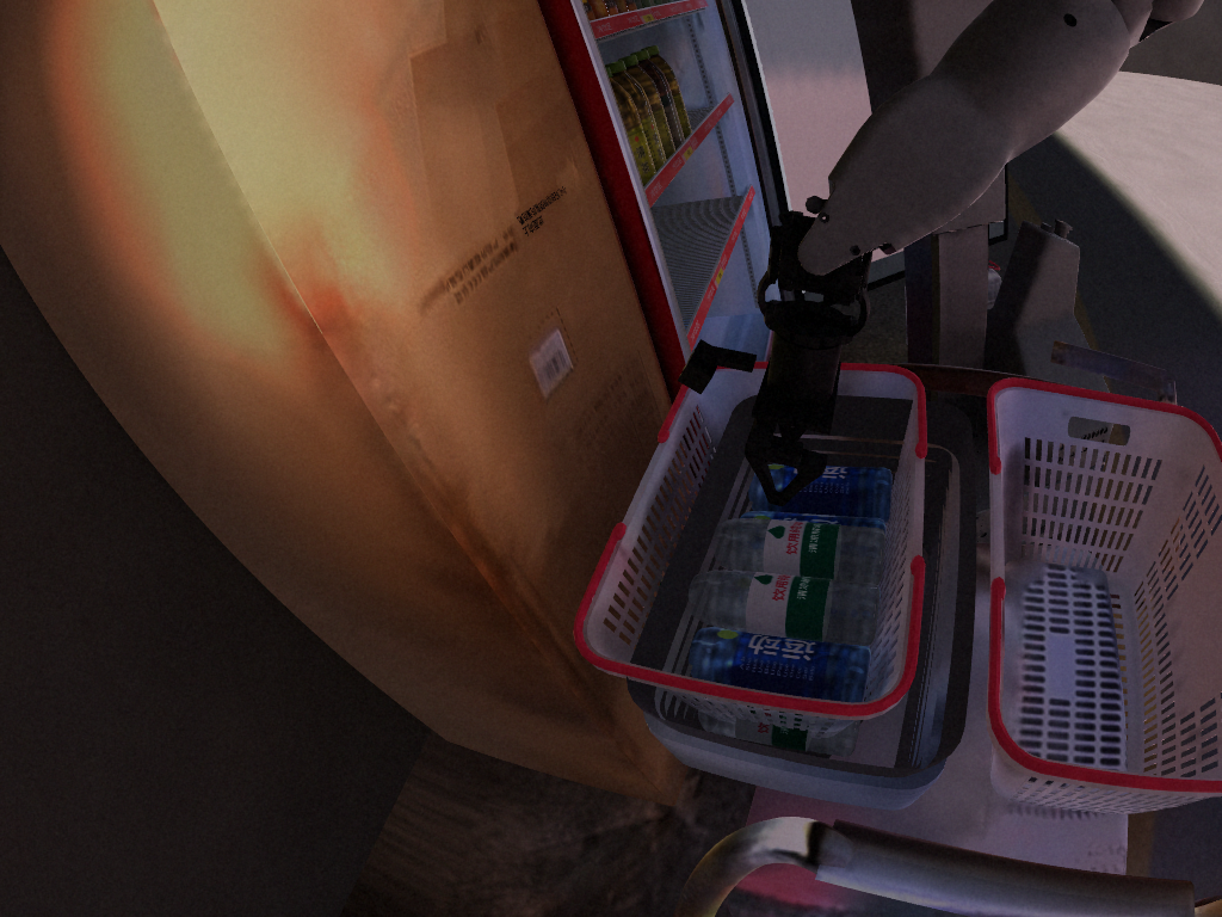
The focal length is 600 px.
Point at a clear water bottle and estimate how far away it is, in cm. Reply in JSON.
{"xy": [826, 598], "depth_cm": 52.7}
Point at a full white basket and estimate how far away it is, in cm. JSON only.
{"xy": [586, 626], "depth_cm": 53.1}
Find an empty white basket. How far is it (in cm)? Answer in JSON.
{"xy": [1164, 437], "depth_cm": 48.2}
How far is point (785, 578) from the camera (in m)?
0.56
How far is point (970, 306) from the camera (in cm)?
90.6
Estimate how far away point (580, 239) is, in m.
0.64
